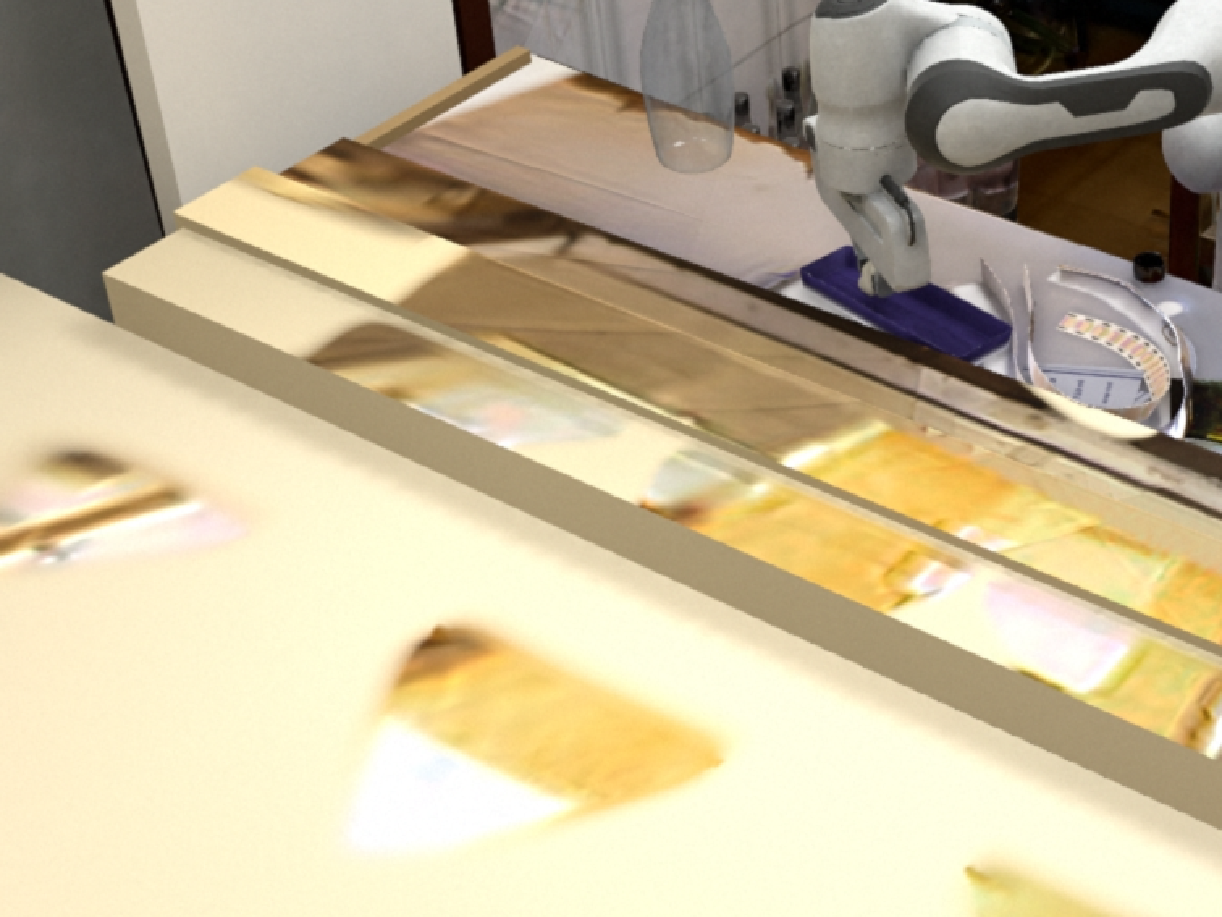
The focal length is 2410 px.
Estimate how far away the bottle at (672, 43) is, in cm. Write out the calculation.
Actual size ≈ 8.7 cm
Edge pixels: (641, 46), (727, 38)
Size in pixels = √((727 - 641)² + (46 - 38)²) = 86 px
Distance from the camera = focal length · actual size / size in pixels = 2410 · 8.7 / 86 = 243.8 cm
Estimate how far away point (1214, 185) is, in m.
2.458
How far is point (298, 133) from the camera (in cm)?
252.4
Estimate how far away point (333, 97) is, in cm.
255.1
